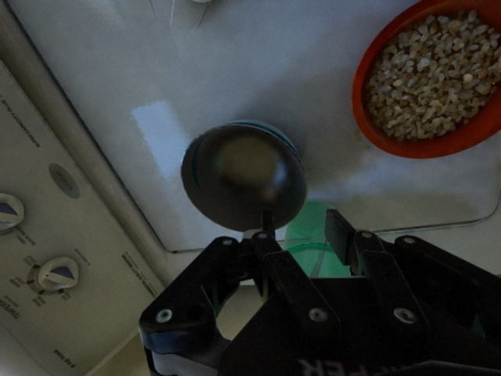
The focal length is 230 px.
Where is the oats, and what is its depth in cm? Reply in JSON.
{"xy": [437, 76], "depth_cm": 17.4}
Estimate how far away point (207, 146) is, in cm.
23.3
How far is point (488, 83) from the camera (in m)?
0.171
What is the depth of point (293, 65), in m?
0.206
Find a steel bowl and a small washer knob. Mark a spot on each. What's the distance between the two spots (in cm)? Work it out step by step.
Steel bowl: at (251, 175), depth ~ 26.1 cm
Small washer knob: at (62, 269), depth ~ 28.2 cm
Gap in the image plane ~ 25.6 cm
Depth gap = 28.2 - 26.1 = 2.1 cm
Total distance = sqrt(gap in the image plane**2 + depth gap**2) = sqrt(25.6**2 + 2.1**2) = 25.7 cm
